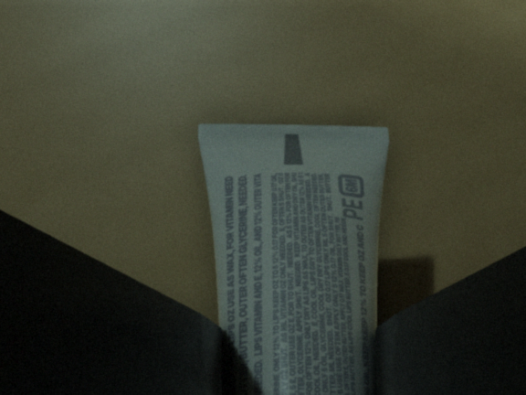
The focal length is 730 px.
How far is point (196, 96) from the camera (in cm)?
12.7
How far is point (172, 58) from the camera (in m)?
0.129
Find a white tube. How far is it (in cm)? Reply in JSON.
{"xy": [296, 255], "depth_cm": 8.2}
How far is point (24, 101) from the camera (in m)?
0.129
